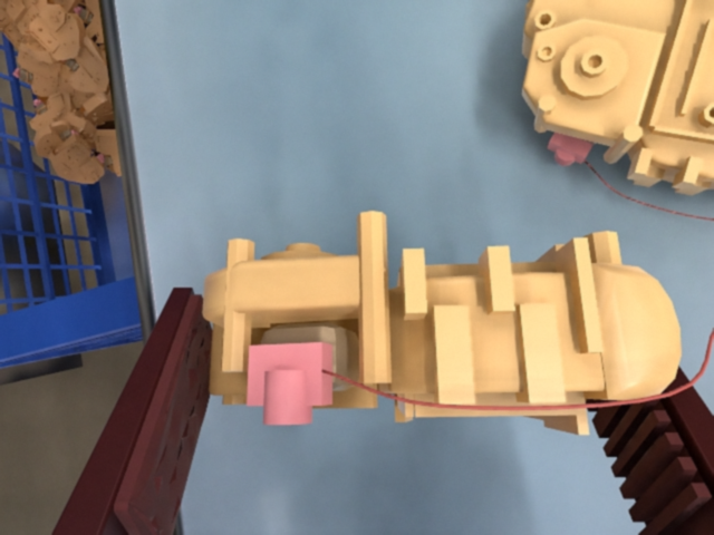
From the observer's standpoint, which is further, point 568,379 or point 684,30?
point 684,30

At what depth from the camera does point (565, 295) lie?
0.070 metres

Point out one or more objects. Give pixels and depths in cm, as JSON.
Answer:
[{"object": "tan subassembly", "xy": [549, 312], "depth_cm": 6.7}]

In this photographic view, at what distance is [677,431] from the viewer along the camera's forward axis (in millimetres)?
78

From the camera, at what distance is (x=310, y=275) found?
7.7 centimetres

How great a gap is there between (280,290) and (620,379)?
0.168 feet

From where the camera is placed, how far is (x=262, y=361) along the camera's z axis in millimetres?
73

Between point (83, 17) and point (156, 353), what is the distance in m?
0.866

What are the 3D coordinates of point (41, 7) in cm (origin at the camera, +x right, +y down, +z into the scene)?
(-48.7, -40.2, 74.2)

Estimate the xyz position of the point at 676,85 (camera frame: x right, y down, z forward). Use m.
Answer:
(0.089, -0.051, 0.133)

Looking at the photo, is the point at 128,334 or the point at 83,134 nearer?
the point at 128,334

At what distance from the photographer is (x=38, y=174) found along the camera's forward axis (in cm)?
82.0

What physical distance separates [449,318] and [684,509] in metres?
0.047

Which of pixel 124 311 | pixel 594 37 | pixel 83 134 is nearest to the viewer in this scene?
pixel 594 37

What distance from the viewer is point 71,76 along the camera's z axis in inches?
30.43

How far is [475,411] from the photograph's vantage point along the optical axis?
74mm

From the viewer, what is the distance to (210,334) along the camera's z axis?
0.104 meters

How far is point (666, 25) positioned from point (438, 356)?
0.423 feet
